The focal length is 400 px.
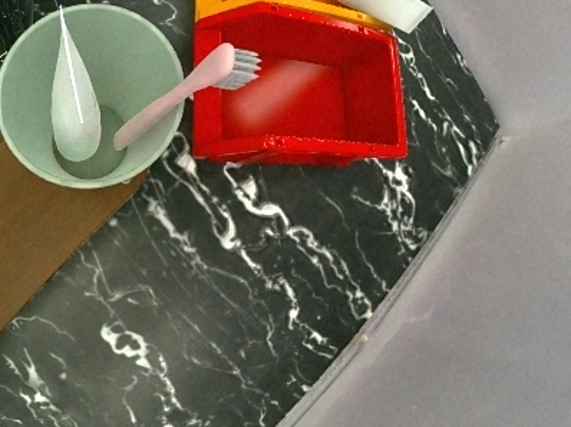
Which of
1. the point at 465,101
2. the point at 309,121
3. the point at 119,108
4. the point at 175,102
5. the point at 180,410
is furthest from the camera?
the point at 465,101

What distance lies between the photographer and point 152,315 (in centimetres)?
31.2

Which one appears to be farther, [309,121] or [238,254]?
[309,121]

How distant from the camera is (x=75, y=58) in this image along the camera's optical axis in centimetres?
13.0

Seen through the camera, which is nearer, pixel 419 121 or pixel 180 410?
pixel 180 410

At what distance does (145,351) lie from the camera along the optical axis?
30.7cm

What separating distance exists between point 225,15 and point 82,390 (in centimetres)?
33.3

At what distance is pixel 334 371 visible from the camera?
41.3cm

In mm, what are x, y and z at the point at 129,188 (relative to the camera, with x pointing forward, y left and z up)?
(278, 116, 18)

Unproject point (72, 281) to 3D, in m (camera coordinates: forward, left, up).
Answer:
(0.281, 0.169, -0.055)

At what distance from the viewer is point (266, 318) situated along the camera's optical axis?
36.1cm

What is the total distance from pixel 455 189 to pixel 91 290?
44.2 centimetres

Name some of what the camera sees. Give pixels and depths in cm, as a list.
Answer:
- pink toothbrush [224, 59]: 12.2 cm

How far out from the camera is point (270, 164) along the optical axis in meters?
0.365

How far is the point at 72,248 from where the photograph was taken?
0.257 m

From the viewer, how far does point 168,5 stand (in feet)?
1.046

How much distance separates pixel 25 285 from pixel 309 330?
26.3 centimetres

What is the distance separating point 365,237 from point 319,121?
13.1 centimetres
